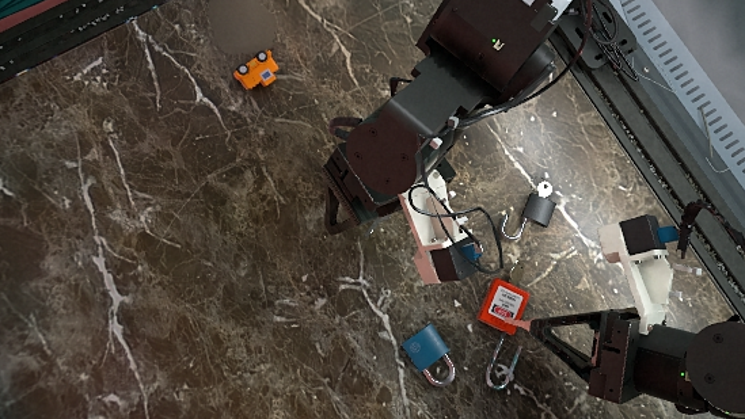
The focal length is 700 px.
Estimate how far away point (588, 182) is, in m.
0.789
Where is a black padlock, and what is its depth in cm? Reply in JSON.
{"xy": [542, 205], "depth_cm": 76.5}
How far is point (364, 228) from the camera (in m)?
0.759
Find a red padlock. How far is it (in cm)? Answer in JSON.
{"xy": [500, 293], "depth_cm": 73.0}
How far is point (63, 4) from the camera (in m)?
0.844
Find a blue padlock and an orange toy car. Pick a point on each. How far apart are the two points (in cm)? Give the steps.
Blue padlock: at (428, 353), depth ≈ 71.6 cm
Orange toy car: at (259, 68), depth ≈ 77.3 cm
Difference in the image plane ≈ 34.8 cm
Depth difference = 77.3 − 71.6 = 5.7 cm
Distance = √(difference in the image plane² + depth difference²) = √(34.8² + 5.7²) = 35.3 cm
